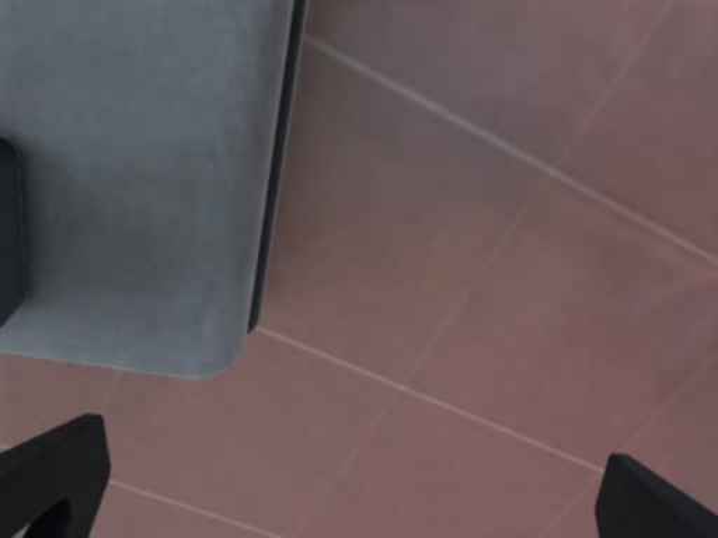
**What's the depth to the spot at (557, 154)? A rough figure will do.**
roughly 62 centimeters

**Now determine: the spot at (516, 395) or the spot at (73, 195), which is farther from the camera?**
the spot at (516, 395)

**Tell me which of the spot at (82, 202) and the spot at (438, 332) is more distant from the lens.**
the spot at (438, 332)

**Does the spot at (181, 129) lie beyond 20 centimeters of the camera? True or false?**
true

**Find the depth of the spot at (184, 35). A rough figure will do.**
roughly 38 centimeters

